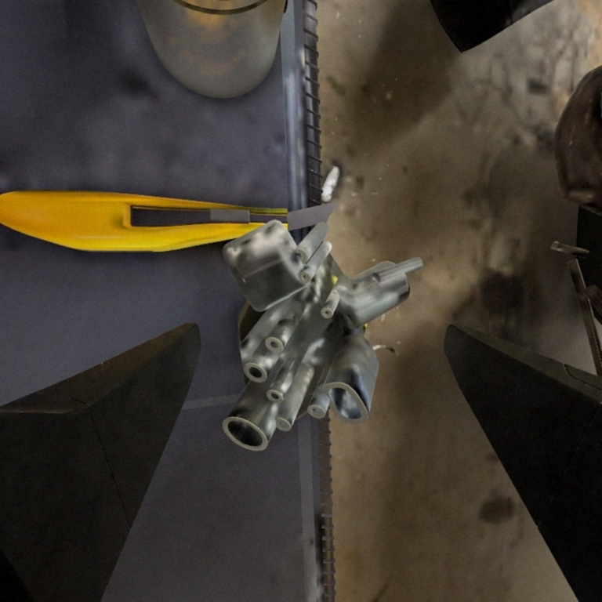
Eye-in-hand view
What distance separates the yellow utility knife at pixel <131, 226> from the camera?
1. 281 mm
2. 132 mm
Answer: 2
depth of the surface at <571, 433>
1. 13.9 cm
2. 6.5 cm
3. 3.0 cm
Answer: 2
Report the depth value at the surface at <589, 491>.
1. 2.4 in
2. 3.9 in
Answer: 1
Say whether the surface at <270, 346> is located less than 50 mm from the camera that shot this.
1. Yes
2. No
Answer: 2
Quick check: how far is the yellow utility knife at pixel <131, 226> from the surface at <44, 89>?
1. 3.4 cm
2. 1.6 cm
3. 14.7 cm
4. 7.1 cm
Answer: 4
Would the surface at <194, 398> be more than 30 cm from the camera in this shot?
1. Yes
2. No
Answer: 2
